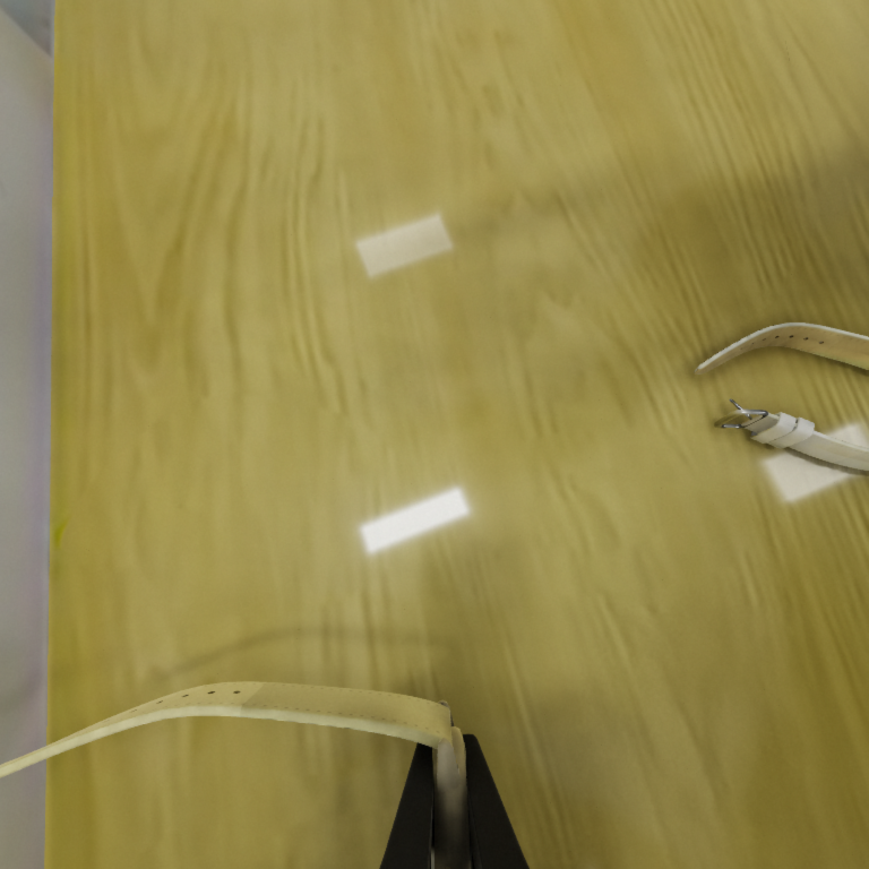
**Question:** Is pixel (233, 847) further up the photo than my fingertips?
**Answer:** no

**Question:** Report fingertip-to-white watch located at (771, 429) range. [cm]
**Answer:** 16.3

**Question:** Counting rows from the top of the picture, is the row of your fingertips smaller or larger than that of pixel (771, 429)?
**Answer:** larger

